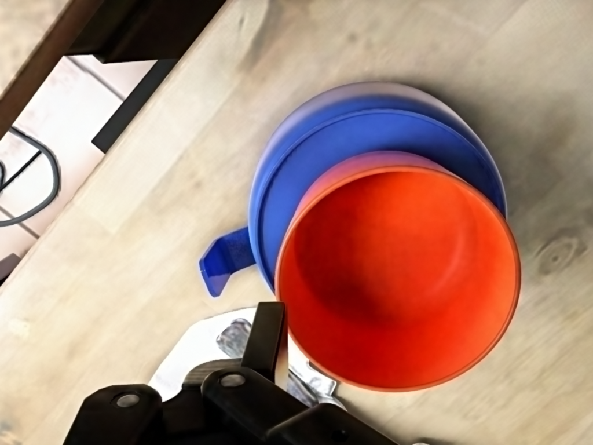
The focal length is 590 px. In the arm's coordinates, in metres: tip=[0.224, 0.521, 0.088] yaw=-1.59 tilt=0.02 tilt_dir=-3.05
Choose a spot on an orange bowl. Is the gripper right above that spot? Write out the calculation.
Orange bowl: at (376, 279)
Where the gripper would land: (412, 249)
Gap right in the picture ~ -0.014 m
Gap up in the picture ~ -0.012 m
Picture right, in the arm's axes = (cos(yaw), sin(yaw)) = (cos(-1.59), sin(-1.59)) = (-0.019, -1.000)
Picture up, in the arm's axes = (-sin(yaw), cos(yaw)) = (1.000, -0.019)
Move = gap right * picture right + gap up * picture up = -0.014 * (-0.019, -1.000) + (-0.012) * (1.000, -0.019) = (-0.012, 0.014) m
Target = tip + move = (0.224, 0.521) + (-0.012, 0.014) = (0.212, 0.535) m
Length of the move = sqrt((-0.012)**2 + 0.014**2) = 0.018 m
Lined up (within 0.02 m)? 0.018 < 0.02, so yes
